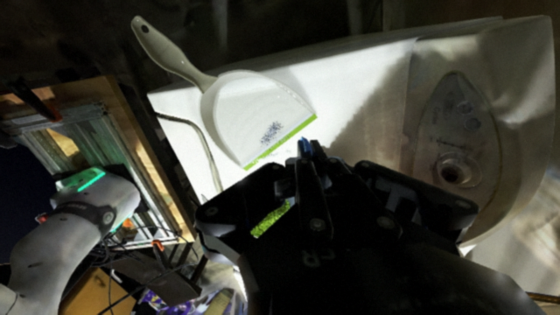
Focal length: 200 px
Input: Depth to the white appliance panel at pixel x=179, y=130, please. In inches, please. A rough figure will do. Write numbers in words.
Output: Nineteen inches.
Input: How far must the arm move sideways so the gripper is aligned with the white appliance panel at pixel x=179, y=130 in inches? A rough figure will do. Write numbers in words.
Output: Left ten inches.
